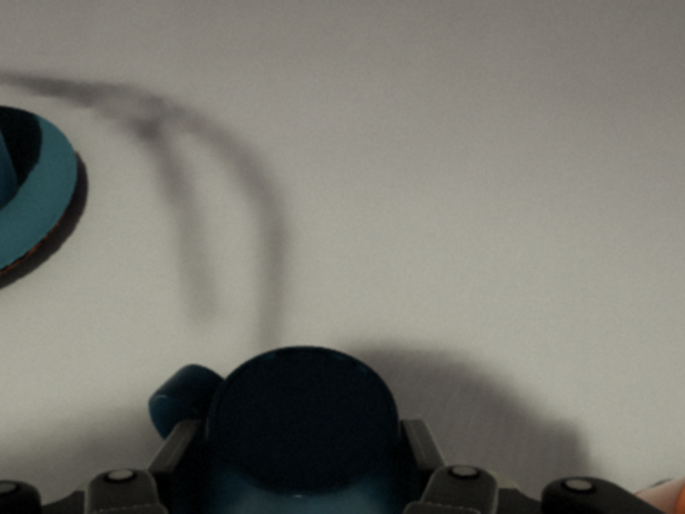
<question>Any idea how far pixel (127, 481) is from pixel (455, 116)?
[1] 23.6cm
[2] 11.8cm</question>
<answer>1</answer>
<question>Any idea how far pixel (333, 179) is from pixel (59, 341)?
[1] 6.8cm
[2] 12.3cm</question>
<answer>2</answer>
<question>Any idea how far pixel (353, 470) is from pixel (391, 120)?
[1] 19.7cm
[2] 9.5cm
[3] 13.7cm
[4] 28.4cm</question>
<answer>1</answer>
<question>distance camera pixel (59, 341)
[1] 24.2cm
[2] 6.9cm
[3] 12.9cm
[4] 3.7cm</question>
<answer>1</answer>
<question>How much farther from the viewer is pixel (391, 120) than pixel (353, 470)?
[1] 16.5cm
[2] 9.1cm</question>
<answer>1</answer>
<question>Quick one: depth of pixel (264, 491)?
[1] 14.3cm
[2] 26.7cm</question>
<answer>1</answer>
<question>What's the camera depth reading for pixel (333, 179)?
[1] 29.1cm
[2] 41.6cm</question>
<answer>1</answer>
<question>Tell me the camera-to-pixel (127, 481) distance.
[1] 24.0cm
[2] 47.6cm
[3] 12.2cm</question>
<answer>3</answer>
